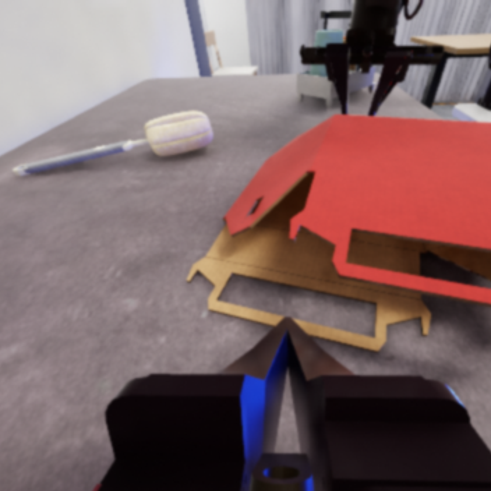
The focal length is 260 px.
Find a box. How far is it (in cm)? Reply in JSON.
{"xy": [352, 189], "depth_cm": 19.1}
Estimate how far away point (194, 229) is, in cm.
27.7
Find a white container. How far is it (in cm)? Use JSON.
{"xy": [318, 91], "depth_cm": 57.3}
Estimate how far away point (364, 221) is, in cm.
16.3
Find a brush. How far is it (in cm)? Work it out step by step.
Position in the image: (177, 140)
Opposite edges: (20, 164), (210, 126)
Span in pixels = sqrt((210 - 20)**2 + (164 - 126)**2) = 194 px
Real span ~ 28.2 cm
Depth = focal length * real span / span in pixels = 260 * 28.2 / 194 = 37.8 cm
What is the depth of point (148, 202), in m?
0.318
